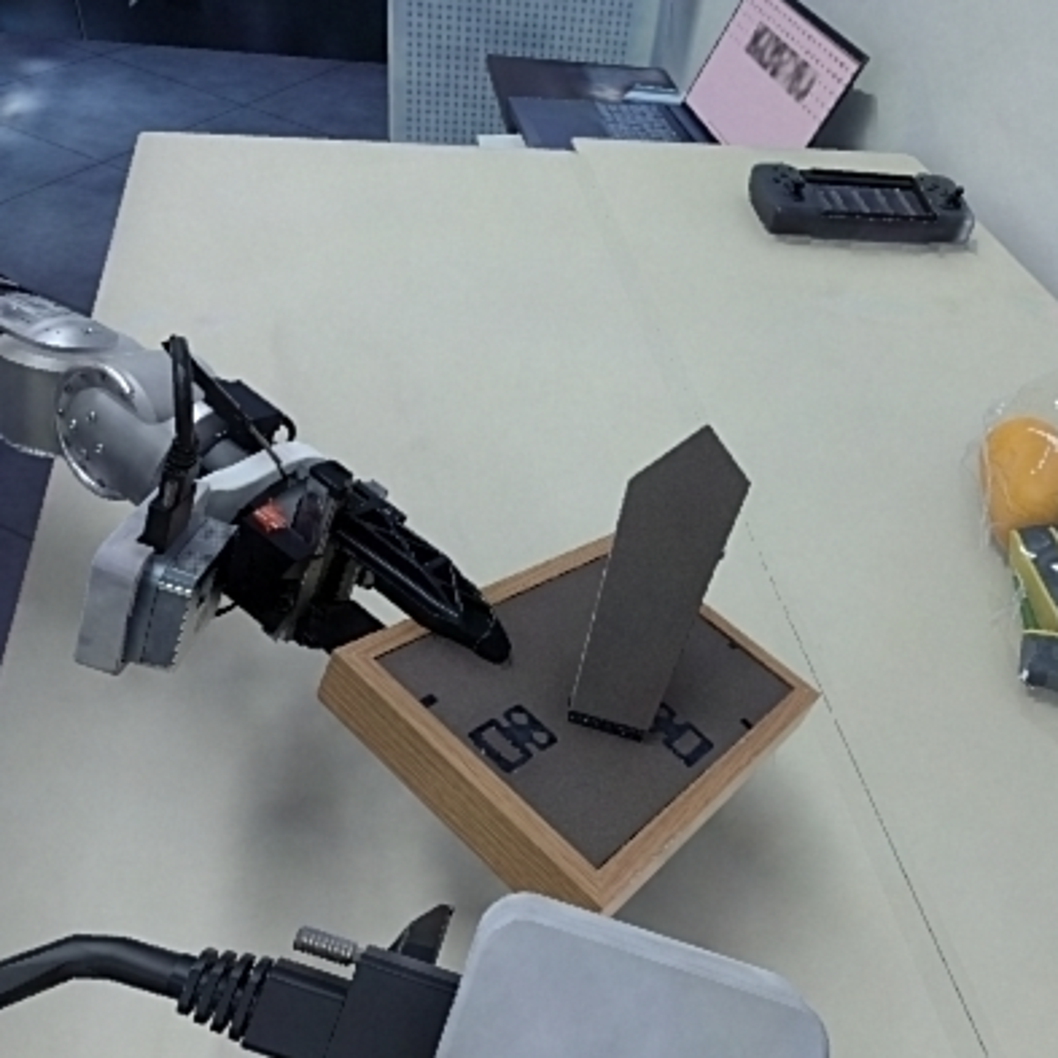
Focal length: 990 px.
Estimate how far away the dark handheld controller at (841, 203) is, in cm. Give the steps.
Actual size ≈ 22.3 cm
Edges: (748, 197), (974, 213)
Size in the image = √((974 − 748)² + (213 − 197)²) = 227 px
Depth = focal length × actual size ÷ size in the image = 990 × 22.3 ÷ 227 = 97.3 cm
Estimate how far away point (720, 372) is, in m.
0.756
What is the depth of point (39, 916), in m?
0.391
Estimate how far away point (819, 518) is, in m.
0.647
